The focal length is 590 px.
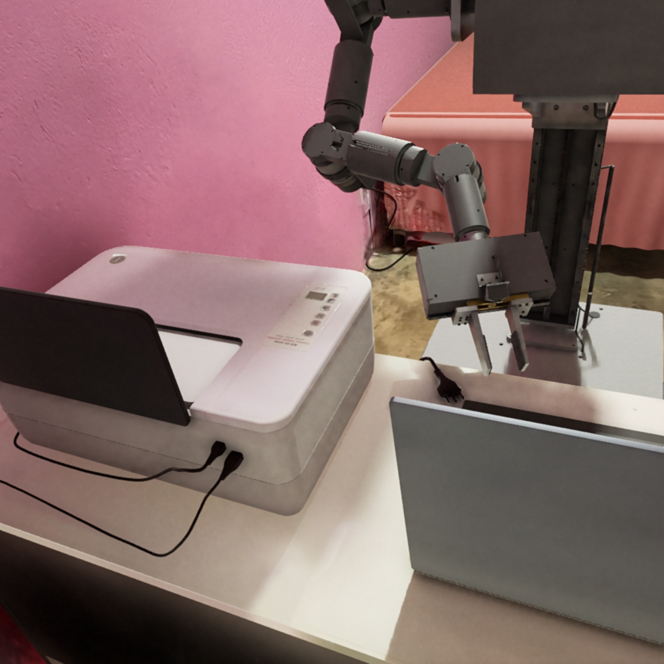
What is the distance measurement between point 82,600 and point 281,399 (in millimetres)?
413

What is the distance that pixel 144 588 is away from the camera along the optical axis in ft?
2.096

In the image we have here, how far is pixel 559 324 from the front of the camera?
144.9cm

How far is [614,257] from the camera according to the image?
2.383 m

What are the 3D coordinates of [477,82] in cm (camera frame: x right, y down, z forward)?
(23.9, -41.1, 97.5)

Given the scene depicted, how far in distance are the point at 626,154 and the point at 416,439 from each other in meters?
1.977

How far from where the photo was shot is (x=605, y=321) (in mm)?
1525

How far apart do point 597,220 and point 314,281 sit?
179.0 centimetres

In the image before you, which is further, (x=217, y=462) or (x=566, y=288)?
(x=566, y=288)

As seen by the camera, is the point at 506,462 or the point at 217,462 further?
the point at 217,462

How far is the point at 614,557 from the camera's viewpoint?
42.8 centimetres

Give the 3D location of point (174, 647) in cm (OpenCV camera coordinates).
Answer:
(-18.9, 37.9, 71.2)

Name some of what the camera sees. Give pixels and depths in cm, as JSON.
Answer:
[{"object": "thin black cable", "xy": [2, 482], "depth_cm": 72.0}, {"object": "grey laptop", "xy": [486, 502], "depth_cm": 44.0}, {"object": "white printer", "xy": [251, 338], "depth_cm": 65.9}]

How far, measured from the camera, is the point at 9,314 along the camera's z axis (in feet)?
1.890

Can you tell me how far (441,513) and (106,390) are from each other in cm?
34.7

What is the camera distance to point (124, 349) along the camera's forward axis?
0.538m

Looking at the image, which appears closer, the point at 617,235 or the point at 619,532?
the point at 619,532

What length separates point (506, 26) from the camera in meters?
0.912
